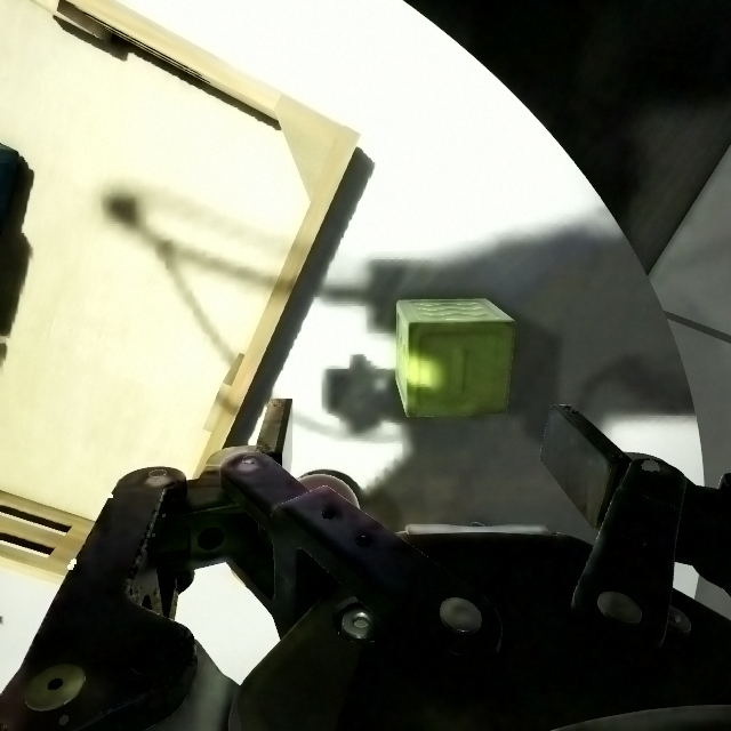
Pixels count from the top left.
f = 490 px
What's the distance from my viewpoint to the yellow green block at column 448, row 362, in centimetres? Leave out the unit.
25.3
Depth reading at pixel column 548, row 555, in centimetres? Leave out the unit.
8.9
What's the camera-distance offset of pixel column 431, row 483 beyond pixel column 93, row 709, in centimetres? Leave out the unit.
28.4
